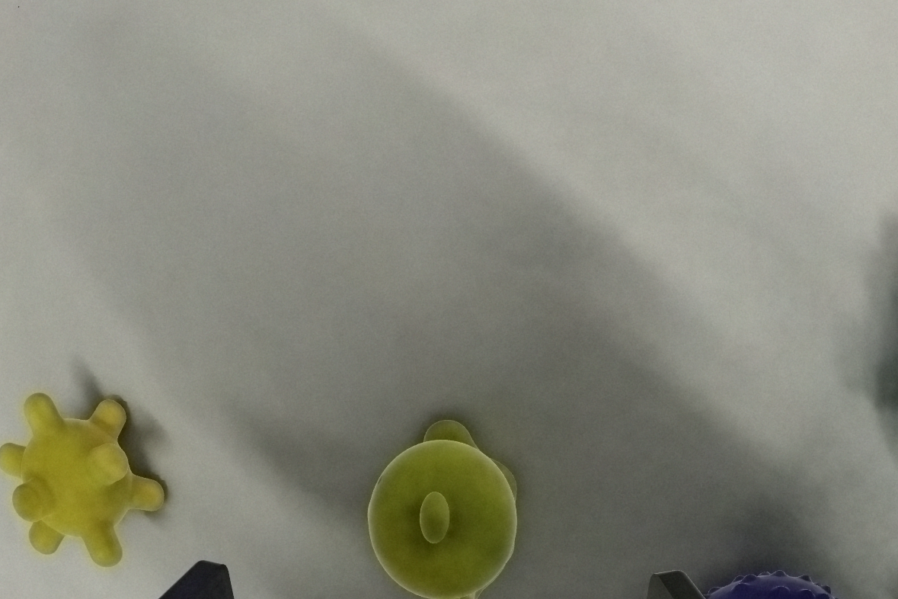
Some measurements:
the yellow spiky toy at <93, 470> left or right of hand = Left.
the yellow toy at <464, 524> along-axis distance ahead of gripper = 0.007 m.
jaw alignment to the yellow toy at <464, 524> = Right: 0.005 m, up: 0.014 m.
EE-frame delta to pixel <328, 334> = Left: 0.045 m, up: 0.050 m, forward: 0.082 m.
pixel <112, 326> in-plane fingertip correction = Left: 0.149 m, up: 0.047 m.
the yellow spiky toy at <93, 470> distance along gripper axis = 0.039 m.
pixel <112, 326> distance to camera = 0.177 m.
